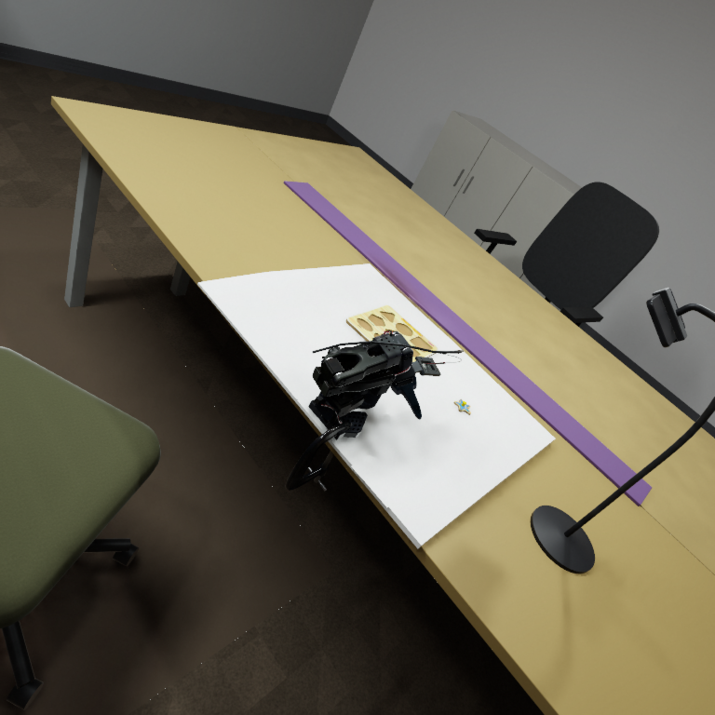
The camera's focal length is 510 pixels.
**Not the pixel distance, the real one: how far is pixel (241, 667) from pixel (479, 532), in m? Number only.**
0.77

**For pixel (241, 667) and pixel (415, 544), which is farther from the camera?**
pixel (241, 667)

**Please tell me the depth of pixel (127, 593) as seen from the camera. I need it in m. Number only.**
1.29

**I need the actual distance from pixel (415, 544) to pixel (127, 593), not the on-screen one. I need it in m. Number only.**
0.86

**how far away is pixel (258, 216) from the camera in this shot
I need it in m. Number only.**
1.46

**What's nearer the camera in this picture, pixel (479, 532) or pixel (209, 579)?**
pixel (479, 532)

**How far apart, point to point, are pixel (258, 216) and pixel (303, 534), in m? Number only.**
0.99

